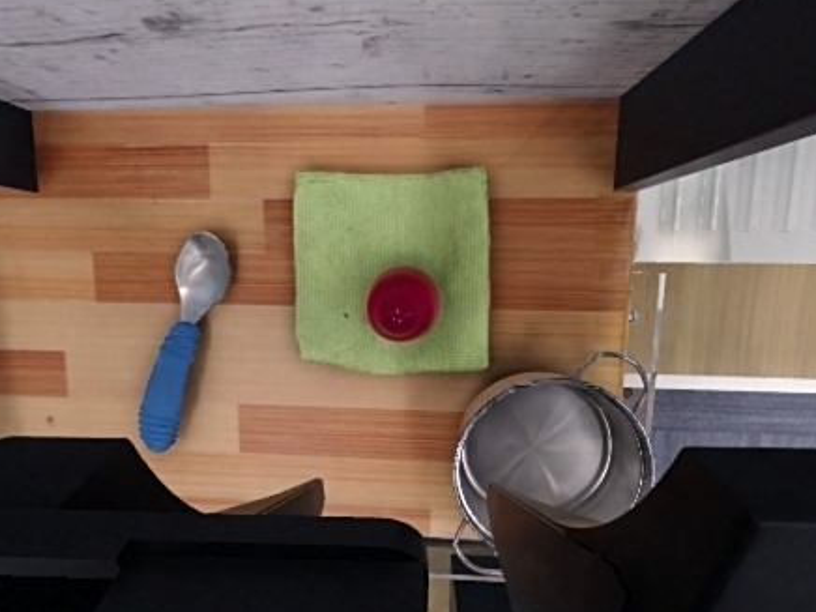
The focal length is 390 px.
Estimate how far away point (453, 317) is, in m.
0.210
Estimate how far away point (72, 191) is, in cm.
22.8
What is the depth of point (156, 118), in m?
0.220
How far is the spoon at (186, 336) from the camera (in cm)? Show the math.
Real span ~ 13.2 cm
Edges: (159, 452), (211, 234)
Span in pixels = sqrt((211 - 159)**2 + (452 - 234)**2) = 224 px
Depth = focal length * real span / span in pixels = 390 * 13.2 / 224 = 23.0 cm
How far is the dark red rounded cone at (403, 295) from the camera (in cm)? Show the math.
Real span ~ 3.9 cm
Edges: (403, 263), (403, 342)
Span in pixels = 342 - 263 = 79 px
Depth = focal length * real span / span in pixels = 390 * 3.9 / 79 = 19.3 cm
